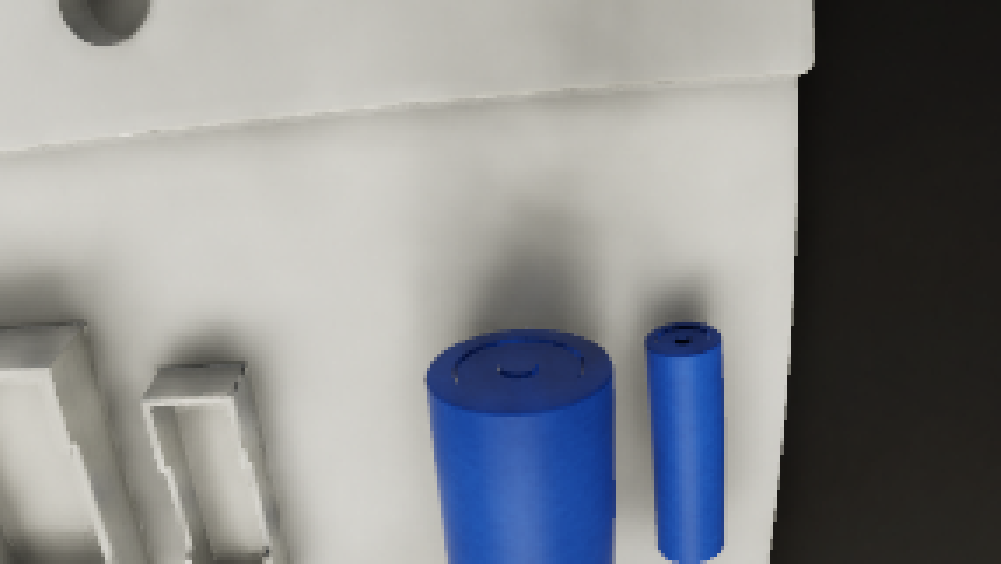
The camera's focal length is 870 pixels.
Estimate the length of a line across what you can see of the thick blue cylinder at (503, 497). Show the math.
Real size ≈ 3.2 cm
Edges: (437, 497), (616, 497)
Size in pixels = 616 - 437 = 179 px
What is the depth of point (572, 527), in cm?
14.3
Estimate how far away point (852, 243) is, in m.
0.172
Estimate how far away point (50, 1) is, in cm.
13.3
